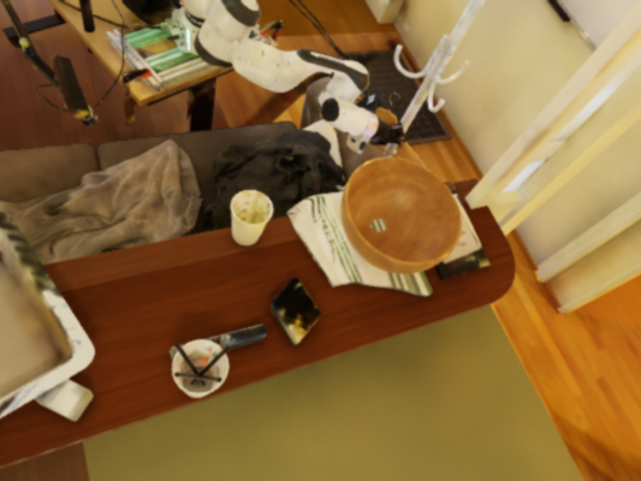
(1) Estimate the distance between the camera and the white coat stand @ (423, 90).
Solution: 1.74 meters
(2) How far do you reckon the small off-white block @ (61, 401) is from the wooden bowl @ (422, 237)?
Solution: 0.81 meters
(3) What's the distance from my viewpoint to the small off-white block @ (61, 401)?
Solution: 0.84 meters
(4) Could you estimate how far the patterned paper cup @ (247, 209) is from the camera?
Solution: 1.10 meters
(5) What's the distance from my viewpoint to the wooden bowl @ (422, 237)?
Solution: 1.19 meters
